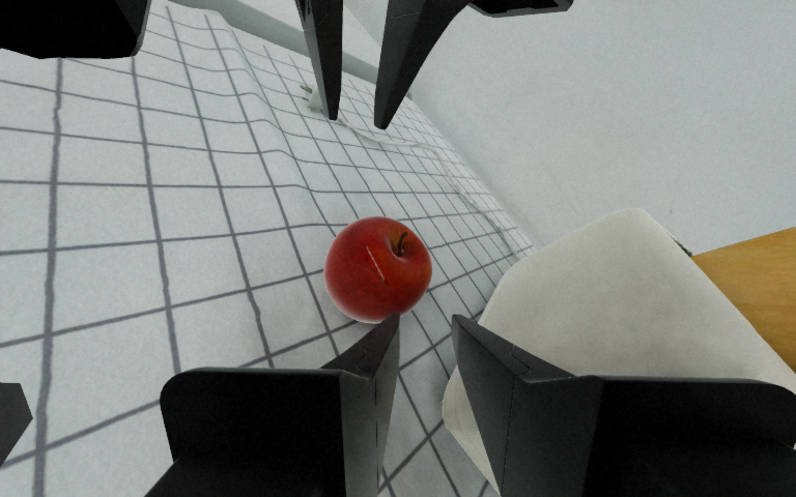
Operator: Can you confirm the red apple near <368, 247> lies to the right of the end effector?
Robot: no
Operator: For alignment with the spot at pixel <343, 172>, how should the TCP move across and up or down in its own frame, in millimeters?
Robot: 88 mm to the left / 93 mm up
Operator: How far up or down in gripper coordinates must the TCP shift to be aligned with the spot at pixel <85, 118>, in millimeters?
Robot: 116 mm up
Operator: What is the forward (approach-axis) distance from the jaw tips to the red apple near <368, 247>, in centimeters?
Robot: 3.7 cm
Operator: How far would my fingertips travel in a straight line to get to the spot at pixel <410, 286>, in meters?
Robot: 0.040 m
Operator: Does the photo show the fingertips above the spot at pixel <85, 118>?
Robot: no
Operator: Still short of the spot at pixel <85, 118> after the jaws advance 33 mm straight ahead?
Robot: yes
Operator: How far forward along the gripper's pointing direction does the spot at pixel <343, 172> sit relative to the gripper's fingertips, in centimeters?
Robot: 19.9 cm
